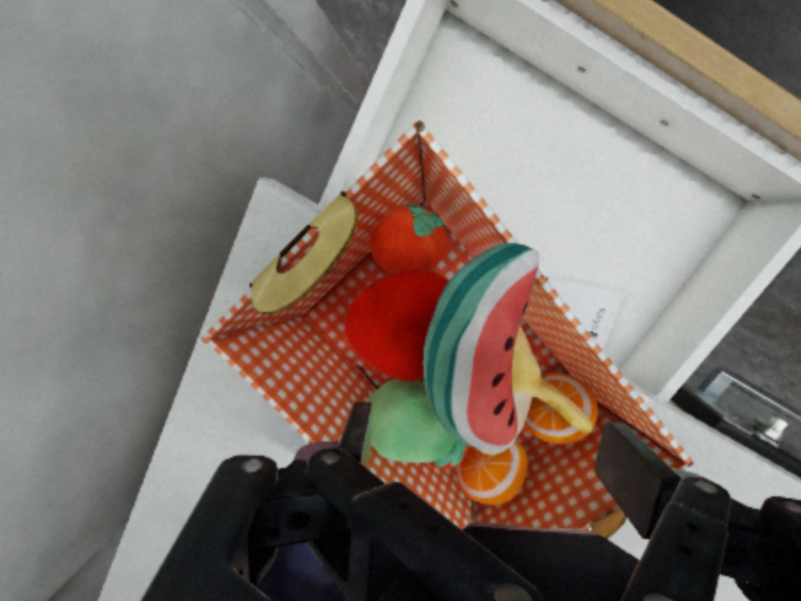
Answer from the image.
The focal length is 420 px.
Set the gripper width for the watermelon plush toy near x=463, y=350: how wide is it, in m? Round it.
That'd be about 0.05 metres.
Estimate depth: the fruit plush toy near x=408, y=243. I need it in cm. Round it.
The camera is 27 centimetres from the fruit plush toy near x=408, y=243.
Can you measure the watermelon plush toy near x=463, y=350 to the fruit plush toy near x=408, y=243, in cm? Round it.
It comes to 9 centimetres.
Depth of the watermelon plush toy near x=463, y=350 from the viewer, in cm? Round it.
About 21 centimetres.
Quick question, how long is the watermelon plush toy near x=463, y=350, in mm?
Best guess, 112 millimetres.
